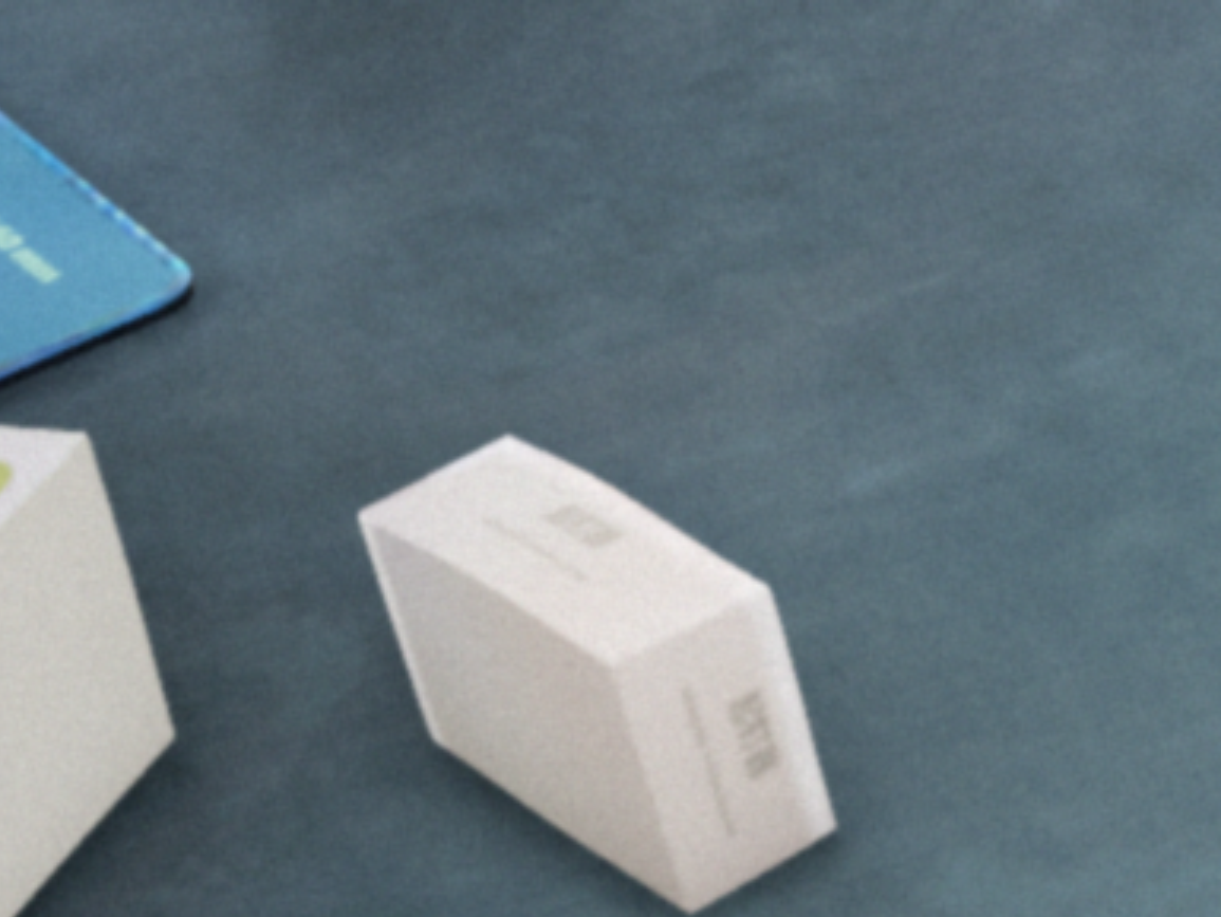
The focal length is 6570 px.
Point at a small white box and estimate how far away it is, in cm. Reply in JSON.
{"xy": [512, 553], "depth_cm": 81.3}
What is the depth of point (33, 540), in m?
0.84
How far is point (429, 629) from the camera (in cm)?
83.3
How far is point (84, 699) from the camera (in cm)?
85.1
